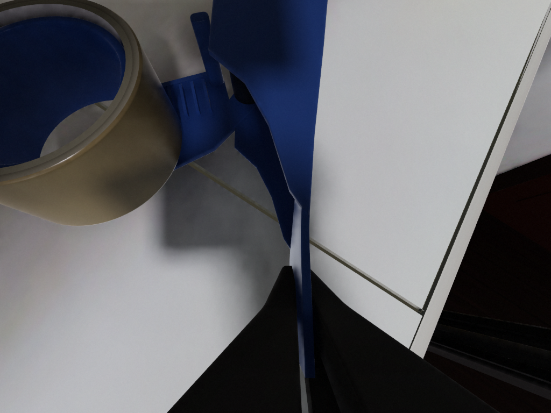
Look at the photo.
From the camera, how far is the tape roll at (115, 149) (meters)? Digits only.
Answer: 0.097
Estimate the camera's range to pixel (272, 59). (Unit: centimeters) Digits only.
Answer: 8.6
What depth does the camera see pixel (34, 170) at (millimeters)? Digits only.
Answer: 85
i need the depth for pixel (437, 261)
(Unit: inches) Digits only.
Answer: 7.6
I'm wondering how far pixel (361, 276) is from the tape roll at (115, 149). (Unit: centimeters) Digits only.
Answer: 16.1
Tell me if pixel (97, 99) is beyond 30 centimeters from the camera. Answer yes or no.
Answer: No.
